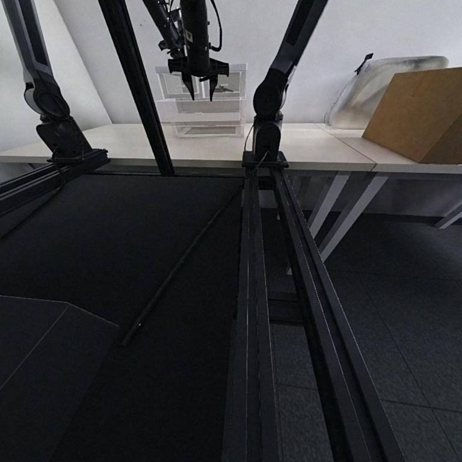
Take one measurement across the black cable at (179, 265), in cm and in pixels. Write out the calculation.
Physical size ≈ 28.2 cm
Edges: (121, 344), (232, 194)
Apparent size = √((232 - 121)² + (344 - 194)²) = 187 px
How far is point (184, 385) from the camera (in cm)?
12.3
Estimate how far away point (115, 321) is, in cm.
15.8
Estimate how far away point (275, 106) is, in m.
0.309
